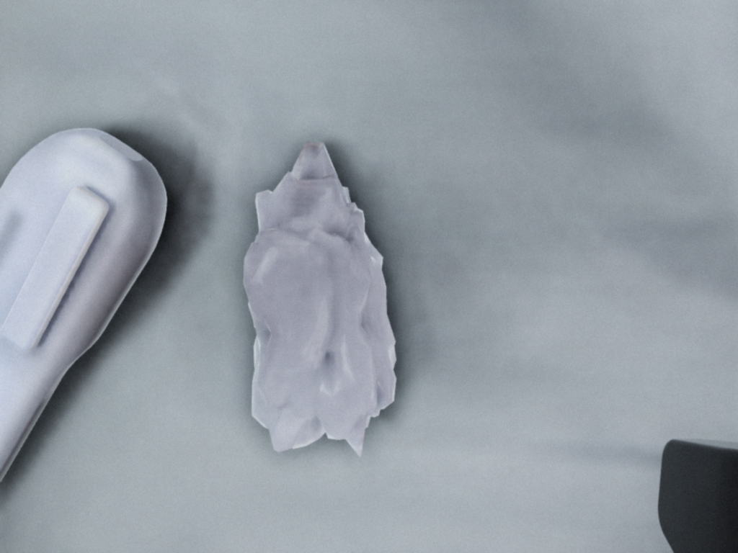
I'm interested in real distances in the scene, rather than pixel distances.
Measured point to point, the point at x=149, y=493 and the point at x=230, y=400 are 3 centimetres apart.
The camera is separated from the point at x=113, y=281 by 12 centimetres.
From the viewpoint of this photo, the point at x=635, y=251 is 12 centimetres away.
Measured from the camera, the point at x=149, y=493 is 14 centimetres away.
